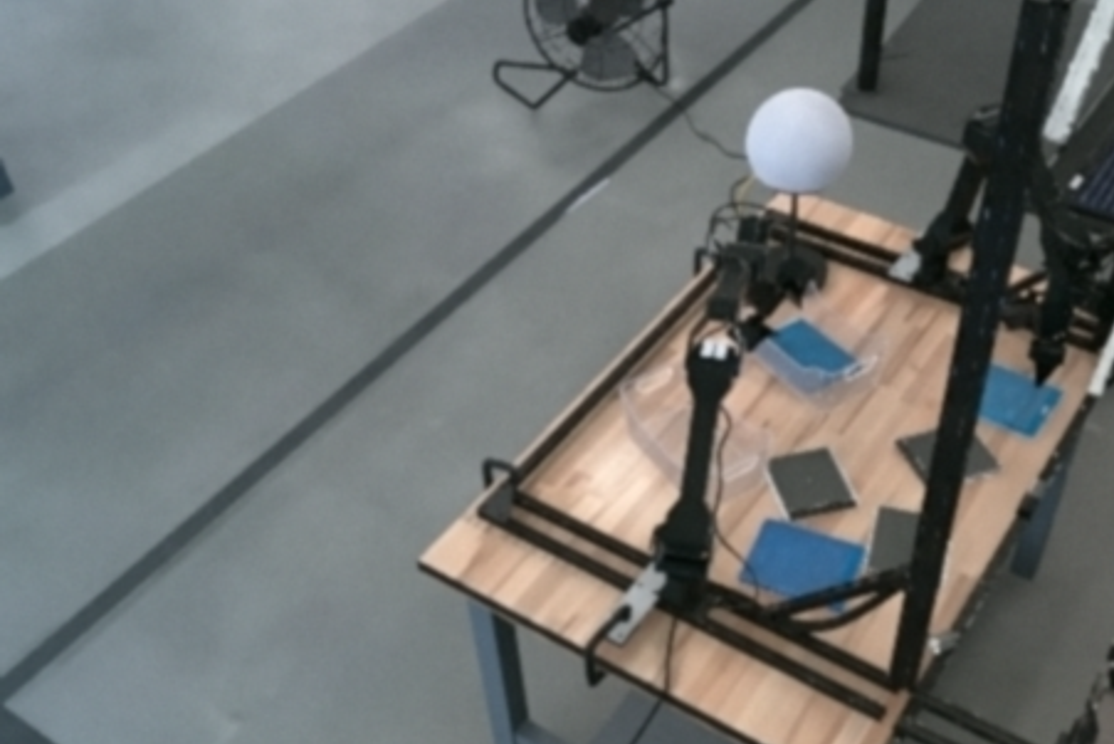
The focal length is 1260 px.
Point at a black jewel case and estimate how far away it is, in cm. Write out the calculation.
Position in the image: (801, 478)
Opposite edges: (773, 491), (844, 475)
Apparent span = √((844 - 773)² + (491 - 475)²) = 73 px
Real span ≈ 12.6 cm
Depth = focal length · real span / apparent span = 1260 · 12.6 / 73 = 217.5 cm
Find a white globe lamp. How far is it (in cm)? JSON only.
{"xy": [806, 119], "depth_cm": 224.0}
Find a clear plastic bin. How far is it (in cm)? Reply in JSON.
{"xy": [848, 337], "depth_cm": 234.1}
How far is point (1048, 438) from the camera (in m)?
2.206
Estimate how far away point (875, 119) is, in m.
2.787
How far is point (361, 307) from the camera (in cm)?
370.1
